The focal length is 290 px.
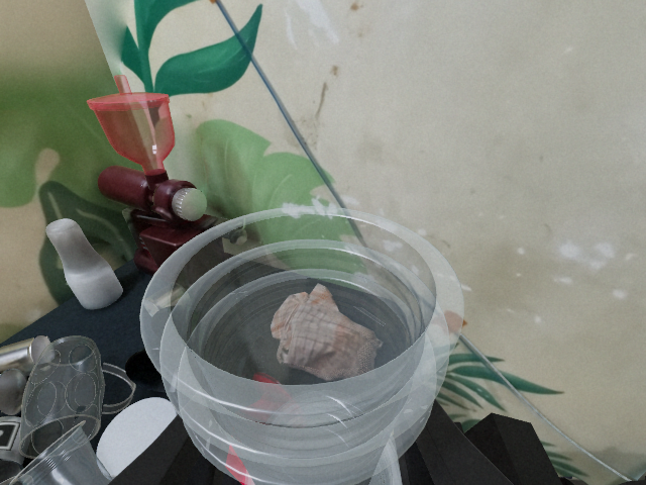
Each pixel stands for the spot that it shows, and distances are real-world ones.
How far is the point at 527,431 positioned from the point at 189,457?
0.486 feet

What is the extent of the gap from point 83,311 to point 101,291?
0.056 meters

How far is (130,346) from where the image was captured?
0.458m

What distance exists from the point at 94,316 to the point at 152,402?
242mm

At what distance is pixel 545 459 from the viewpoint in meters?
0.126

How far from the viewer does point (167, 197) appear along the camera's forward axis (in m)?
0.470

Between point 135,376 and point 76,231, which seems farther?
point 76,231

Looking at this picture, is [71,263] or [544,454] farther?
[71,263]

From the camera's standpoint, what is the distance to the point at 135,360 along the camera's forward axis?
37.1cm

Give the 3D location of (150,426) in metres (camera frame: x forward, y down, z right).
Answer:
(0.346, 0.220, -0.206)

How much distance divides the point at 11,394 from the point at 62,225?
238mm

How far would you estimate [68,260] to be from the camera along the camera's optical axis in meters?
0.470

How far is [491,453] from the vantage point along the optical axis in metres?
0.131

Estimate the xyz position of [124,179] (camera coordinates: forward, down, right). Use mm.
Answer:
(510, -111, -349)

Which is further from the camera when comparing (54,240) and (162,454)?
(54,240)

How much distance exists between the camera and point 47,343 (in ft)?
1.448

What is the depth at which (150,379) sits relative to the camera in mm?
392
